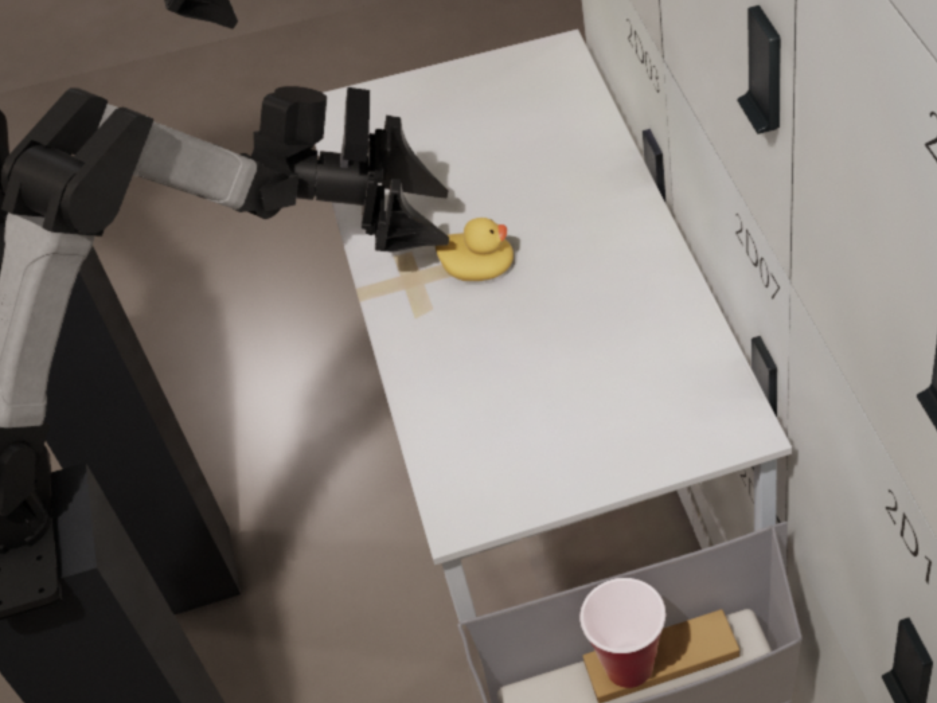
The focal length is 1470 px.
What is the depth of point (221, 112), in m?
3.20
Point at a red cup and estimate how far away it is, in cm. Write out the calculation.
Position in the image: (621, 617)
Edge pixels: (594, 649), (665, 610)
Apparent size = √((665 − 594)² + (649 − 610)²) = 81 px
Actual size ≈ 8.8 cm
Depth = focal length × actual size ÷ apparent size = 1470 × 8.8 ÷ 81 = 159.7 cm
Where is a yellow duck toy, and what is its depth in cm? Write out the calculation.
Position in the image: (476, 249)
Edge pixels: (439, 260), (508, 241)
Apparent size = √((508 − 439)² + (260 − 241)²) = 72 px
Actual size ≈ 8.6 cm
Depth = focal length × actual size ÷ apparent size = 1470 × 8.6 ÷ 72 = 175.6 cm
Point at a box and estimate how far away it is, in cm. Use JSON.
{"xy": [693, 655], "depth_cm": 170.7}
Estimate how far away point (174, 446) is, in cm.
214.7
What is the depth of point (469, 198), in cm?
185.8
